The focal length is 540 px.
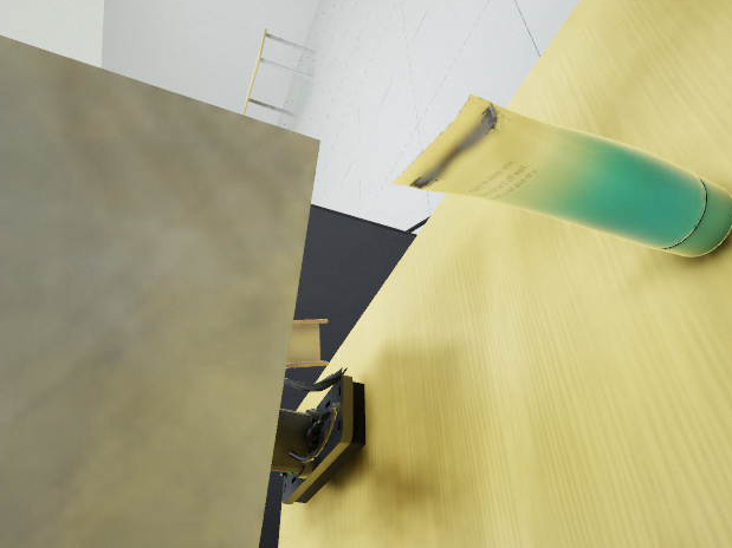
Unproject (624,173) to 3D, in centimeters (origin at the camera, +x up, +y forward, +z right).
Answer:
(3.5, 18.5, 8.9)

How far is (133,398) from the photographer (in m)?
0.236

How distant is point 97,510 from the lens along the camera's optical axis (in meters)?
0.215

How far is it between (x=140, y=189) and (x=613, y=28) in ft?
0.899

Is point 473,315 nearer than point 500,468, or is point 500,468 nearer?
point 500,468

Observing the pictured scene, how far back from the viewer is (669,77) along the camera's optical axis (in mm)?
256

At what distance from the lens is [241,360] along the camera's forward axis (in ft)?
0.856

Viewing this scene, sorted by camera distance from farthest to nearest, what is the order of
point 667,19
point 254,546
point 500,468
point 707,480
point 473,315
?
1. point 473,315
2. point 500,468
3. point 667,19
4. point 254,546
5. point 707,480

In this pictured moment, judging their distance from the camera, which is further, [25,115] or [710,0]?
[25,115]

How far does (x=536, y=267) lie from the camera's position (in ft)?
1.048

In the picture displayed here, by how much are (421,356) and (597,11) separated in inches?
10.52

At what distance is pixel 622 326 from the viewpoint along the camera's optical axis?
247mm

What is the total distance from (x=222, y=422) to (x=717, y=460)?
19.8cm

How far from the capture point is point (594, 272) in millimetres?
273

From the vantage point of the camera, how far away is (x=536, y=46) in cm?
188.4

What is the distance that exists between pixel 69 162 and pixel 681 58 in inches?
11.74

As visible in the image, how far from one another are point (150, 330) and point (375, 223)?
5.013ft

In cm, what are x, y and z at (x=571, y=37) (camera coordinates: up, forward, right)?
(15.1, 34.3, 13.1)

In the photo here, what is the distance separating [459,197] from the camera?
1.442 ft

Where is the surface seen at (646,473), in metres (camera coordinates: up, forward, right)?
(-0.080, 0.217, 0.113)

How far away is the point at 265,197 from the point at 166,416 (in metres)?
0.127

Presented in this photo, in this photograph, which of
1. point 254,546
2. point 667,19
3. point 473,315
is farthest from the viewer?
point 473,315

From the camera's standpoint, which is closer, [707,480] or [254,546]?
[707,480]
